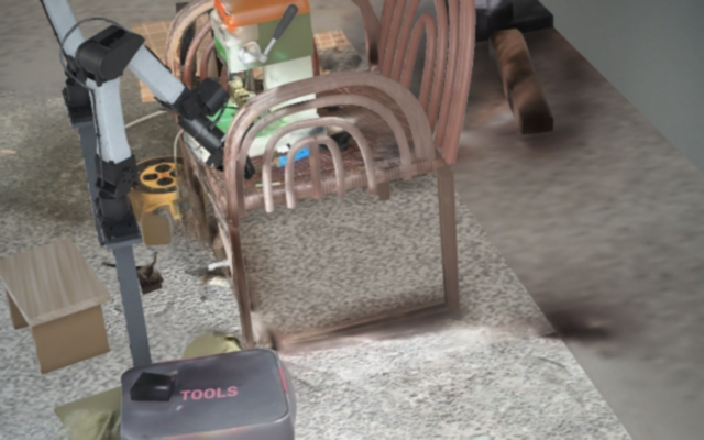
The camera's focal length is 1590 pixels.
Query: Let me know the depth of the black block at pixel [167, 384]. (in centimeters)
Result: 338 centimetres
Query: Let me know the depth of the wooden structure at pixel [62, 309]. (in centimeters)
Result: 366 centimetres
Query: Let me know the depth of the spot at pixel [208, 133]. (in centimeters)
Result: 357 centimetres
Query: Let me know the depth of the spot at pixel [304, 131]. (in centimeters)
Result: 377 centimetres
